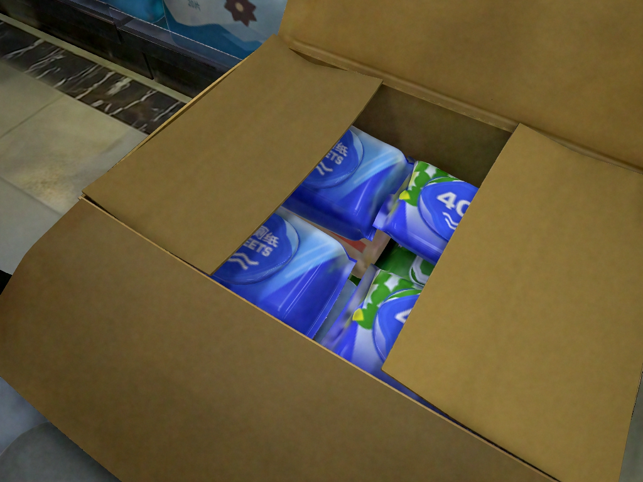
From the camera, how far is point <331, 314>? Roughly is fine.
42 cm

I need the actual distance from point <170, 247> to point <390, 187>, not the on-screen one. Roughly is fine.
22 cm

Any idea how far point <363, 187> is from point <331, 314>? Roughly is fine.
13 cm

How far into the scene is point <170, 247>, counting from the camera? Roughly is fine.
31 cm

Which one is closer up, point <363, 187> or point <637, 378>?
point <637, 378>

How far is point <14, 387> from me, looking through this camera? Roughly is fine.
29 cm

